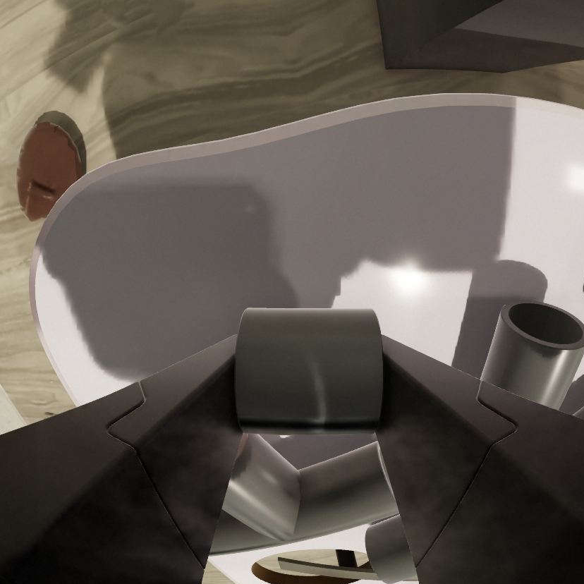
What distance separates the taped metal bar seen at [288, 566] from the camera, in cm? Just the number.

20.7

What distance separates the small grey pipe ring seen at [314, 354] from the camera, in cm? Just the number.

6.7

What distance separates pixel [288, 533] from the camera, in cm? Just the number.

11.3

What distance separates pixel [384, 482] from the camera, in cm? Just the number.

10.6

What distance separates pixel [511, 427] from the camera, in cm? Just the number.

3.4

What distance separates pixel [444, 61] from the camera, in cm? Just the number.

25.6

